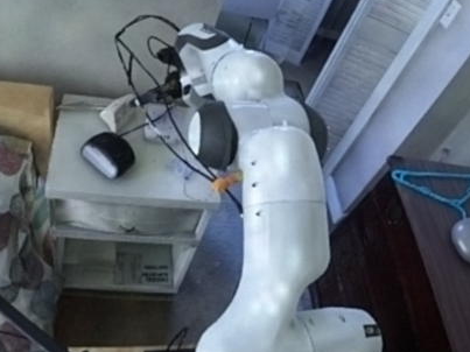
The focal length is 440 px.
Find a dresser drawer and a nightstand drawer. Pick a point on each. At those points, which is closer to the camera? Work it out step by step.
Dresser drawer: at (383, 288), depth ≈ 134.3 cm
Nightstand drawer: at (151, 218), depth ≈ 118.7 cm
Depths: 118.7 < 134.3
Closer to the camera: nightstand drawer
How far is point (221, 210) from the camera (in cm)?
199.9
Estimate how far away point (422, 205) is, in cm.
126.7
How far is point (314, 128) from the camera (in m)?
0.66
